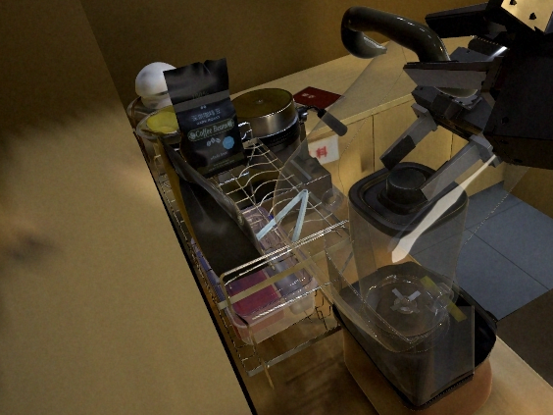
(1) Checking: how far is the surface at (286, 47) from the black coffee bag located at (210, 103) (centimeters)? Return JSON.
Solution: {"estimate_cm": 117.6}
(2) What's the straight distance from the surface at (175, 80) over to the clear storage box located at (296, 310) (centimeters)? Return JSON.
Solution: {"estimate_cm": 47.1}
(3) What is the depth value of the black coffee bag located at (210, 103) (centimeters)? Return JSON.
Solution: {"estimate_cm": 85.5}
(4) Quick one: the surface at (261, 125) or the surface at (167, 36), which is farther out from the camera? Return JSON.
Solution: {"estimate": "surface at (167, 36)"}
